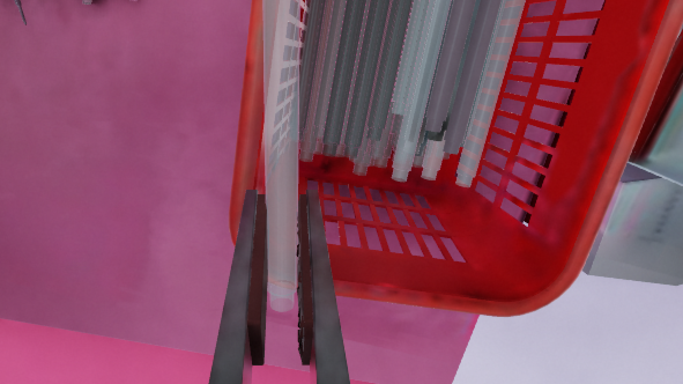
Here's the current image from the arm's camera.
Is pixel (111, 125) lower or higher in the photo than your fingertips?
higher
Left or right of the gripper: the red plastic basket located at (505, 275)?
right
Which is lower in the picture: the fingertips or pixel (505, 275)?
pixel (505, 275)
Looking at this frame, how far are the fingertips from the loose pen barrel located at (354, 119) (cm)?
9.2
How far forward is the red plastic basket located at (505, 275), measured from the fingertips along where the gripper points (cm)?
1.5
